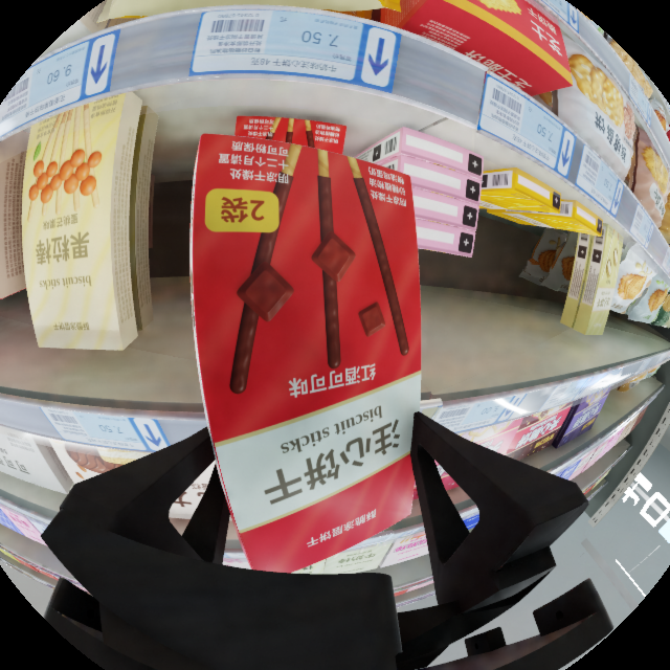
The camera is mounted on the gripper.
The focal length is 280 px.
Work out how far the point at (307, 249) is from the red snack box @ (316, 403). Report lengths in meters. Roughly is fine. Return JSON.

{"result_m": 0.05}

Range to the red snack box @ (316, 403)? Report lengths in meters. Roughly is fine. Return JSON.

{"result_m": 0.08}

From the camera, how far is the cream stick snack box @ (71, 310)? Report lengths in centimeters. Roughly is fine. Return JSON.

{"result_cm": 12}

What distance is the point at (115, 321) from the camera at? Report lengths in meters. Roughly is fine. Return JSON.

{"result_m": 0.13}

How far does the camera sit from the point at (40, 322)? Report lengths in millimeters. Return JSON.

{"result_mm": 112}

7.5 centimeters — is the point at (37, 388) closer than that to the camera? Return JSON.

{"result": false}

